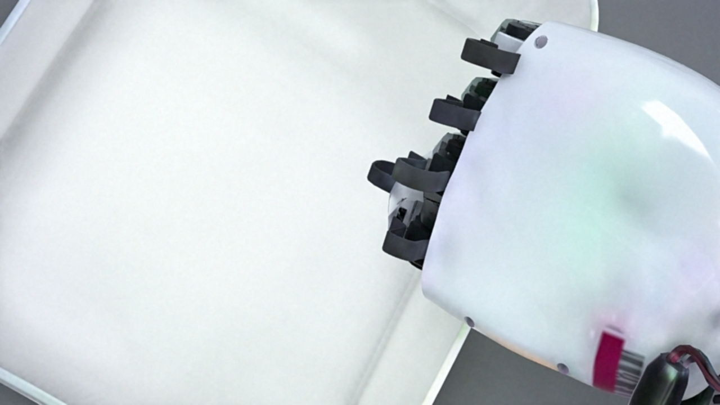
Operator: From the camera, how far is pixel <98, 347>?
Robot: roughly 0.512 m
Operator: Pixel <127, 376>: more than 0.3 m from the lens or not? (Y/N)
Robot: Y
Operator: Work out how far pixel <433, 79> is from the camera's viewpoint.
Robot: roughly 0.590 m
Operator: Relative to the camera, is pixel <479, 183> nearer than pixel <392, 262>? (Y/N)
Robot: Y
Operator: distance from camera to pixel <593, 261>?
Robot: roughly 0.325 m
